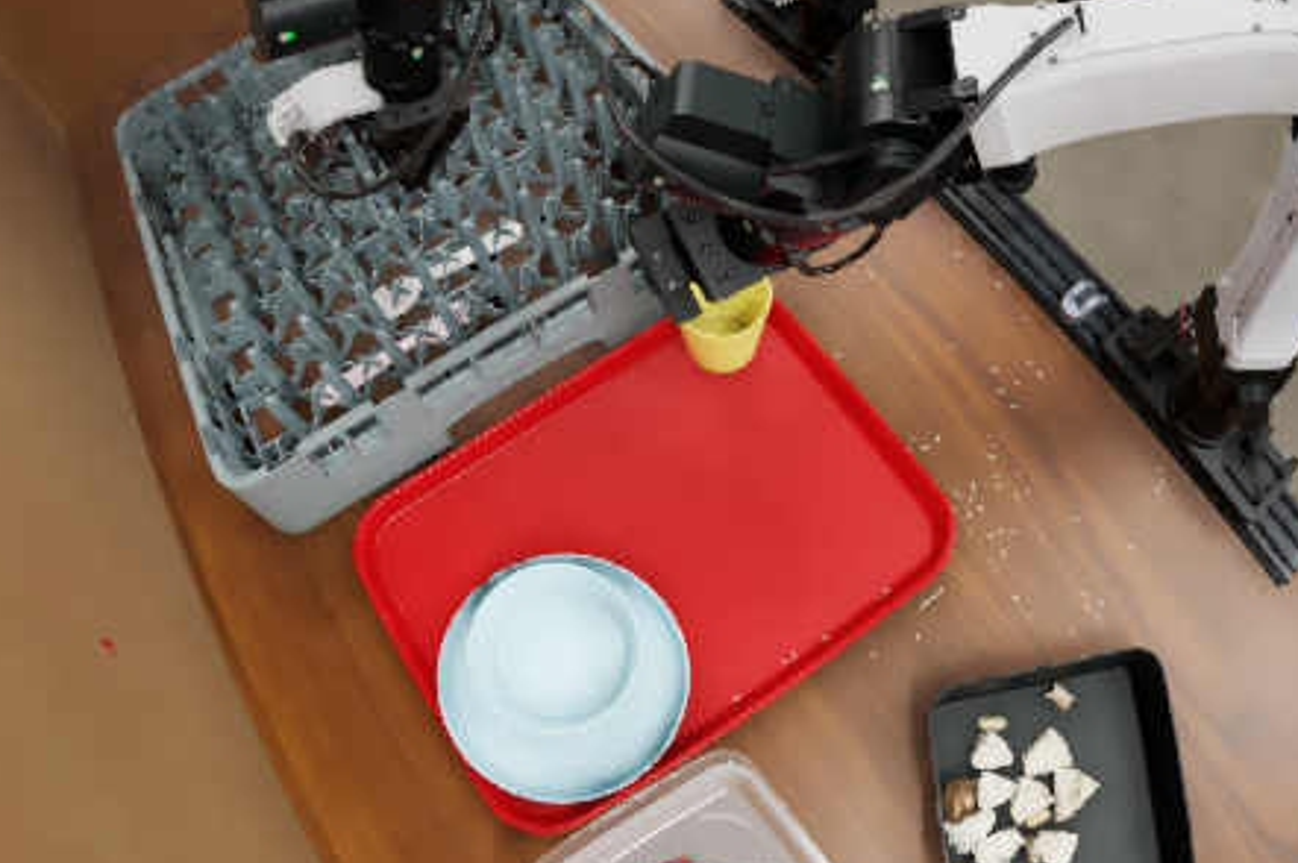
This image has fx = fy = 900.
Could you tell me the width of the light blue bowl seen at (562, 617)? I need it in millimetres. Tell me briefly.
Best guess: 119 mm.
The black bin seen at (1143, 858) — depth? I need it in millimetres. Tell me briefly.
It's 518 mm away.
What distance is the grey dishwasher rack seen at (530, 336) from the camera at? I need it in millimetres. Tell me briefly.
705 mm or so.
How much distance separates the camera from the light blue bowl seen at (562, 617)? I need it in millimetres. Tell me briefly.
636 mm, roughly.
